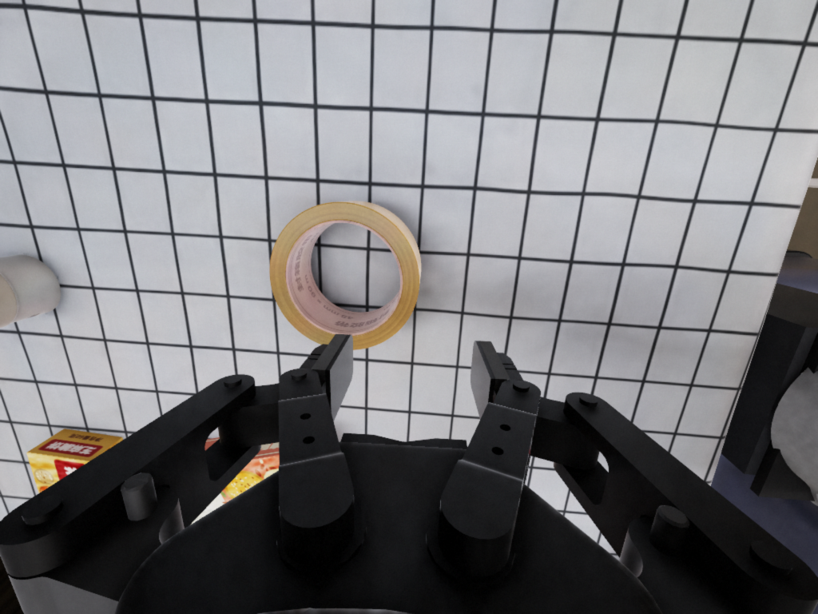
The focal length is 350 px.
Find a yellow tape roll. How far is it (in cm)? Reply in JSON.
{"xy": [293, 289], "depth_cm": 23.7}
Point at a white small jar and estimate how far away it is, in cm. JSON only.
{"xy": [27, 288], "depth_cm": 26.8}
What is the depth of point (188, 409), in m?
0.092
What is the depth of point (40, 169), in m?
0.264
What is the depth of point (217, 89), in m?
0.241
